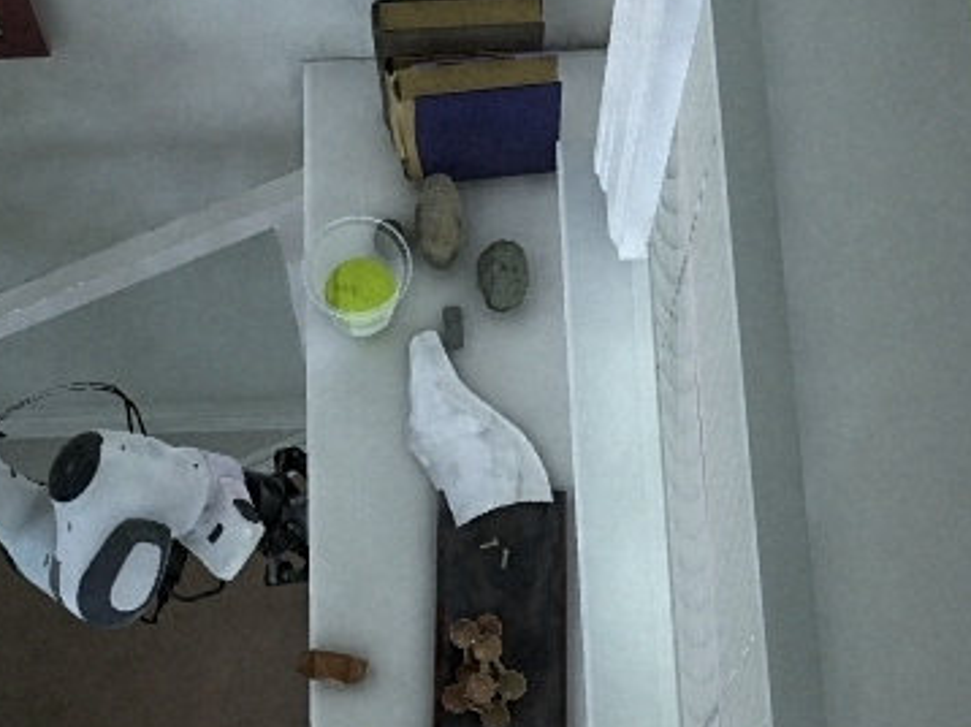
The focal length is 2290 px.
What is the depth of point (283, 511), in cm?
227.1
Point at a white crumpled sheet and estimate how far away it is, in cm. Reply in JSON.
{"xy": [478, 457], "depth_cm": 200.0}
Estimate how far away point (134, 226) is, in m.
2.59
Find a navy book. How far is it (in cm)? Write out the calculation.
Pixel: (503, 123)
Edge pixels: (393, 127), (560, 110)
Span in pixels = sqrt((560 - 393)**2 + (127 - 110)**2) = 168 px
True span ~ 14.9 cm
Distance from the camera = focal length * true span / span in pixels = 2290 * 14.9 / 168 = 203.1 cm
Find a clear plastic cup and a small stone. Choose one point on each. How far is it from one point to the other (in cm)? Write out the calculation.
Clear plastic cup: at (397, 259), depth ~ 203.9 cm
Small stone: at (432, 223), depth ~ 209.6 cm
Difference in the image plane ~ 4.1 cm
Depth difference = 209.6 - 203.9 = 5.7 cm
Total distance = sqrt(difference in the image plane**2 + depth difference**2) = sqrt(4.1**2 + 5.7**2) = 7.0 cm
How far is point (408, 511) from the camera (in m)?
2.03
